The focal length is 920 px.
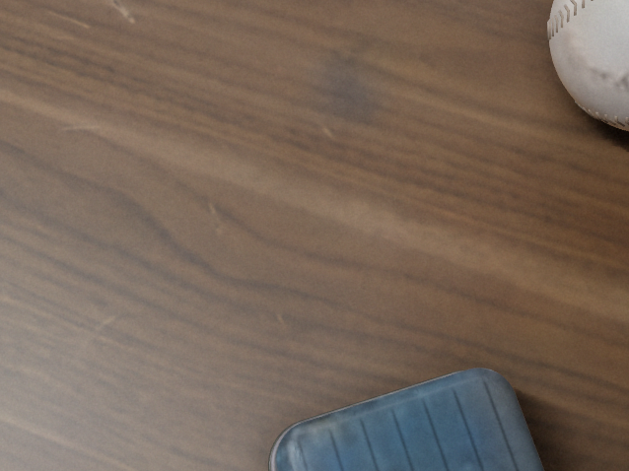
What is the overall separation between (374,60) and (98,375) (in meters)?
0.156

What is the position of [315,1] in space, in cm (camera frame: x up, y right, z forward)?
(9.3, 0.1, 36.2)

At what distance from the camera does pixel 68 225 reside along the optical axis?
33.3cm

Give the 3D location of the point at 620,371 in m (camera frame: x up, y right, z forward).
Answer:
(-0.047, 0.106, 0.319)

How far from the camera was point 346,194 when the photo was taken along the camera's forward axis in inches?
13.30

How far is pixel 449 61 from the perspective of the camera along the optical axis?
35.5 cm

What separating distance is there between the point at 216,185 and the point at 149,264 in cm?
3.8

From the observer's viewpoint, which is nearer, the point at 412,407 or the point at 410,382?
the point at 412,407

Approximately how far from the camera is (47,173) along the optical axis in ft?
1.113

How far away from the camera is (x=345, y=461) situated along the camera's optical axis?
26.4 cm

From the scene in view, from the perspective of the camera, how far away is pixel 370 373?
318 millimetres

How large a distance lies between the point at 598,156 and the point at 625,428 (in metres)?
0.100

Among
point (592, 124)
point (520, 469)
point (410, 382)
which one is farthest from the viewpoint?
point (592, 124)

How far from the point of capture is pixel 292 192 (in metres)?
0.338

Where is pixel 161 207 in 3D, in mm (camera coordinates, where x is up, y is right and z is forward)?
(10, -56, 336)

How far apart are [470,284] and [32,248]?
15.7cm

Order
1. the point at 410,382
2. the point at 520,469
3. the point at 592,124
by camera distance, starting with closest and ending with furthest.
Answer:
the point at 520,469 → the point at 410,382 → the point at 592,124

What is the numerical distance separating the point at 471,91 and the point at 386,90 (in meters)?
0.033

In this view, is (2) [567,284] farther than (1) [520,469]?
Yes

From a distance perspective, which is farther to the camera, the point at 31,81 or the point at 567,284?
the point at 31,81

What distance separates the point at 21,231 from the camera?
0.332 m

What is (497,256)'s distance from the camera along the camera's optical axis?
331 millimetres

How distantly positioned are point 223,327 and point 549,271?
0.387 ft
